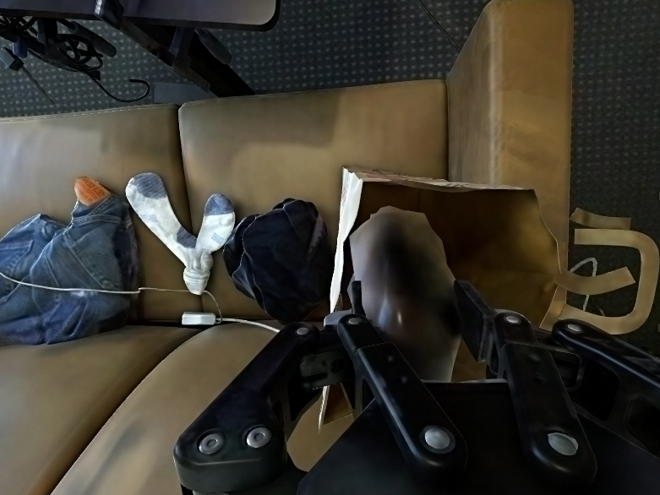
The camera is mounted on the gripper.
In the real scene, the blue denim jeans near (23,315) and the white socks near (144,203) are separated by 13.4 inches, point to point.
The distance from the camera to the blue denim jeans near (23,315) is 28.8 inches.
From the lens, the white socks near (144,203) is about 29.8 inches away.
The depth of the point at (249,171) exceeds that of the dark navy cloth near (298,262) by 3.8 inches.
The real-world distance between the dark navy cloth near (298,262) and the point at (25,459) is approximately 18.6 inches.
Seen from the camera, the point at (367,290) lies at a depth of 5.4 inches.
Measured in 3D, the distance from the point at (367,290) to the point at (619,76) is 53.7 inches.
